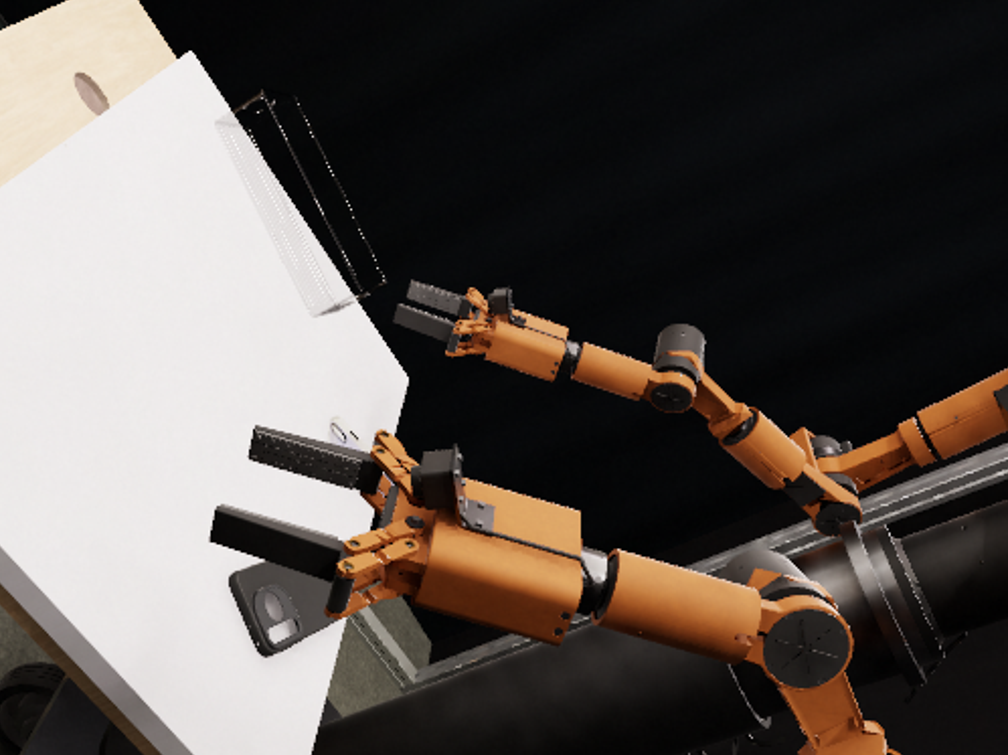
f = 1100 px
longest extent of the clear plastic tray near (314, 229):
0.9 feet
